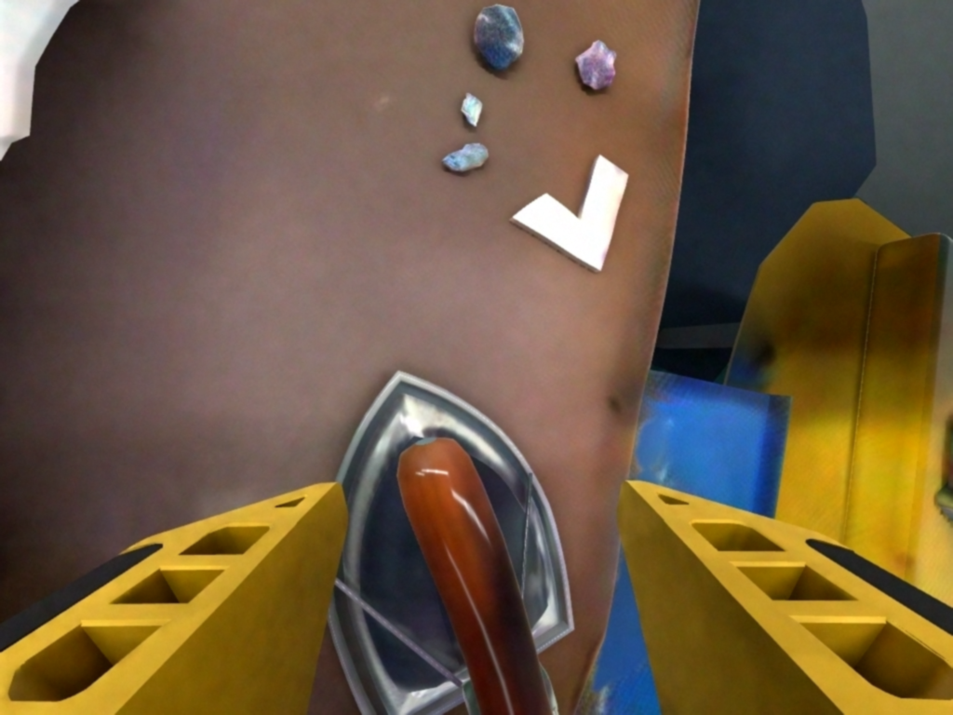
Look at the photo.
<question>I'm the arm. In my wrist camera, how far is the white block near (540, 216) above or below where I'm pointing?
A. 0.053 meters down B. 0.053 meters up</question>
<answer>B.</answer>
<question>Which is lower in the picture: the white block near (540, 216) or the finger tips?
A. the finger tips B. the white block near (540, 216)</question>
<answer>A.</answer>
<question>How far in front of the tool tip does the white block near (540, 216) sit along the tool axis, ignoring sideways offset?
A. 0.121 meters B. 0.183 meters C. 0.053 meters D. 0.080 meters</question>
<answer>B.</answer>
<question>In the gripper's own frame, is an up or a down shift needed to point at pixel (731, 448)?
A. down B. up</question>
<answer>A.</answer>
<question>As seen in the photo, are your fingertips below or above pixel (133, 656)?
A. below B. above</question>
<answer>B.</answer>
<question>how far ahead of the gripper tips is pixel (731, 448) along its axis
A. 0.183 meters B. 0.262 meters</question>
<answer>A.</answer>
